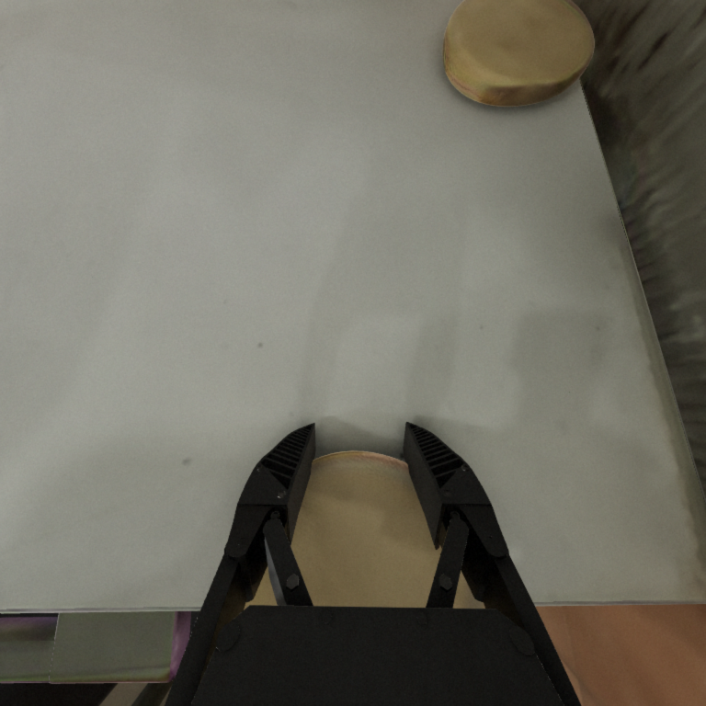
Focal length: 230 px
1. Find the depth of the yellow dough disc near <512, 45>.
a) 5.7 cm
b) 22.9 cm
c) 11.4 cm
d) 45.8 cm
b
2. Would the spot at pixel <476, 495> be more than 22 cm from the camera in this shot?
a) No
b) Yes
a
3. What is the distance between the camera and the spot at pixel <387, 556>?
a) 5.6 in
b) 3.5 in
a
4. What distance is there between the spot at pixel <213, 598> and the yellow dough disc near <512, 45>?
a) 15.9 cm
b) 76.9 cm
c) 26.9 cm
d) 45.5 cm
d
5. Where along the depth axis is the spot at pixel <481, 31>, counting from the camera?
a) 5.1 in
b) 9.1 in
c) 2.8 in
b
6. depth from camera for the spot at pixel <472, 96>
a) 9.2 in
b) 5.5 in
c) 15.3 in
a
